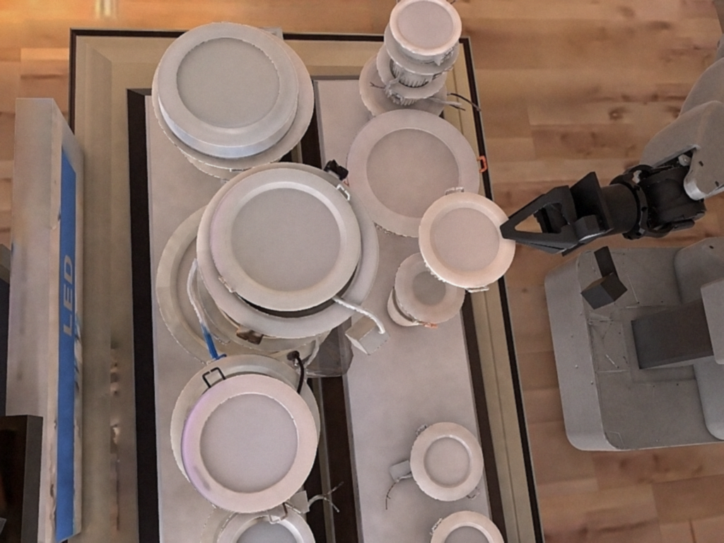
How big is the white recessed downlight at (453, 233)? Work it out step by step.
Physical size ≈ 10.7 cm
Opposite edges: (422, 218), (511, 263)
Size in the image = √((511 − 422)² + (263 − 218)²) = 100 px
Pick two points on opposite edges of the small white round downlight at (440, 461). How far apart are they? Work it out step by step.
Physical size ≈ 12.3 cm
Opposite edges: (388, 468), (482, 457)
Size in the image = √((482 − 388)² + (468 − 457)²) = 95 px
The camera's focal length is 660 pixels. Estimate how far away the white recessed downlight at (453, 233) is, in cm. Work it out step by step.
Distance from the camera = focal length × physical size / size in the image = 660 × 10.7 / 100 = 70.6 cm
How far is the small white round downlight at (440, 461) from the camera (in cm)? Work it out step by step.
Distance from the camera = focal length × physical size / size in the image = 660 × 12.3 / 95 = 85.5 cm
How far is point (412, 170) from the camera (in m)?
0.838
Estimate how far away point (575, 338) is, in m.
1.677
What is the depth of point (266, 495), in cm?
56.9
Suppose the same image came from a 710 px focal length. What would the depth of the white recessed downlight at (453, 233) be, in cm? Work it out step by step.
Distance from the camera = focal length × physical size / size in the image = 710 × 10.7 / 100 = 76.0 cm
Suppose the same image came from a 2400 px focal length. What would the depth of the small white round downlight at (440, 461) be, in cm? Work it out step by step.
Distance from the camera = focal length × physical size / size in the image = 2400 × 12.3 / 95 = 310.7 cm
